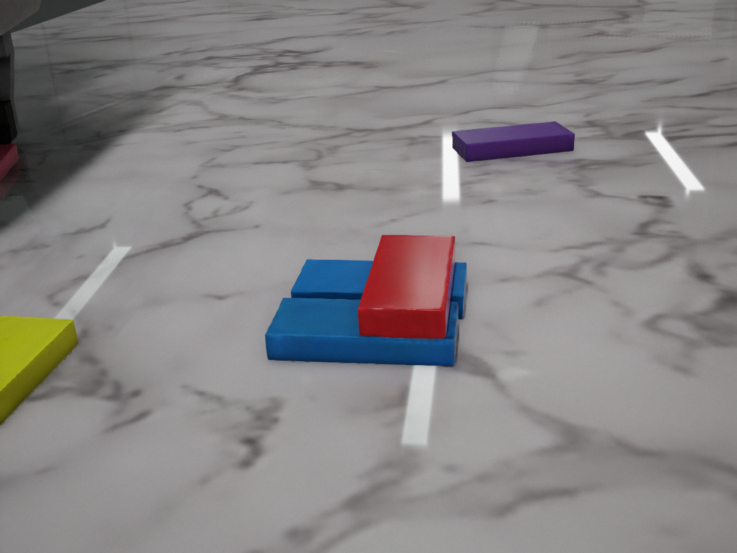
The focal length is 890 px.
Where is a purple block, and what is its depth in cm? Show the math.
Position in the image: (551, 139)
Edge pixels: (452, 147), (574, 135)
Size in the image = √((574 - 452)² + (147 - 135)²) = 123 px
Real size ≈ 4.6 cm
Distance from the camera = focal length × real size / size in the image = 890 × 4.6 / 123 = 33.3 cm
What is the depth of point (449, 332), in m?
0.198
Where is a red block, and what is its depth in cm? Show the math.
Position in the image: (398, 306)
Edge pixels: (366, 283), (451, 288)
Size in the image = √((451 - 366)² + (288 - 283)²) = 85 px
Real size ≈ 2.0 cm
Distance from the camera = focal length × real size / size in the image = 890 × 2.0 / 85 = 20.9 cm
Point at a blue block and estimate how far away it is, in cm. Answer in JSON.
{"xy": [312, 339], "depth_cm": 20.0}
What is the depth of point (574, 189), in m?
0.299
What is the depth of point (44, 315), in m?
0.231
